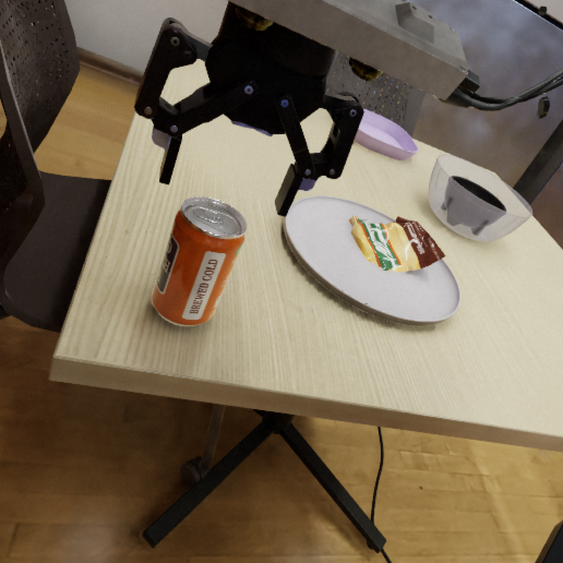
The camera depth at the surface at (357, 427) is 140 cm.
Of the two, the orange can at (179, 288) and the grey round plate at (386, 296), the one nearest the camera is the orange can.
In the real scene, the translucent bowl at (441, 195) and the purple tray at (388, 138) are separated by 37 cm, point to point.
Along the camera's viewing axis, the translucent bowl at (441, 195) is 84 cm out.
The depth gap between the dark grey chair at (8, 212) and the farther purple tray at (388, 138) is 48 cm.
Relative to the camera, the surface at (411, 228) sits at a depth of 71 cm.
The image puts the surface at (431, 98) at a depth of 180 cm.
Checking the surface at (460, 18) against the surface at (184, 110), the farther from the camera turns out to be the surface at (460, 18).
